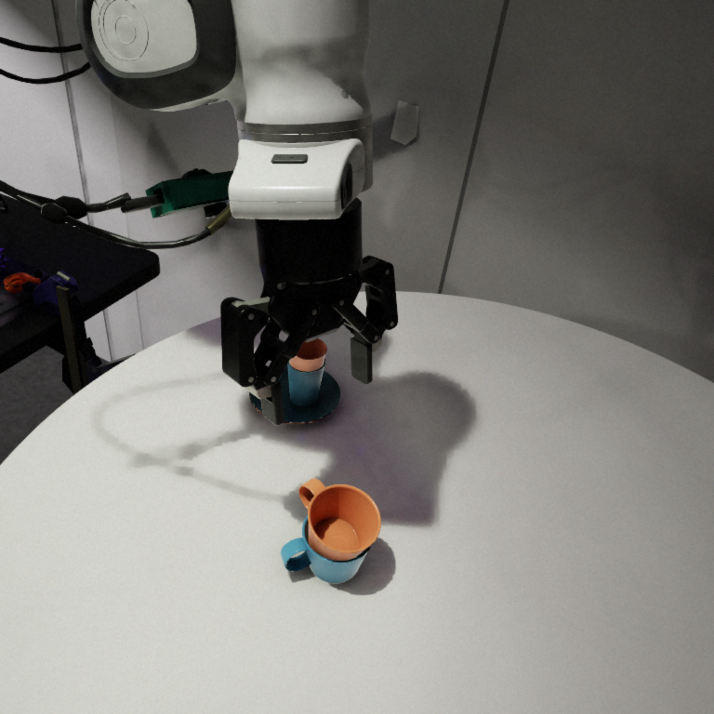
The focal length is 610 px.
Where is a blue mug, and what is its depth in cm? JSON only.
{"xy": [314, 561], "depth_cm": 48.2}
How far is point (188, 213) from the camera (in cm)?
170.9
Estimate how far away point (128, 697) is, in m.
0.414
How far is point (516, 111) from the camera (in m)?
1.085
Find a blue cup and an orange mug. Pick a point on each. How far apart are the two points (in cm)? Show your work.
Blue cup: pixel (309, 383), depth ≈ 63.0 cm
Orange mug: pixel (349, 519), depth ≈ 51.3 cm
Gap across the image ≈ 11.7 cm
Depth gap = 63.0 - 51.3 = 11.7 cm
Total distance = √(gap across the image² + depth gap²) = √(11.7² + 11.7²) = 16.5 cm
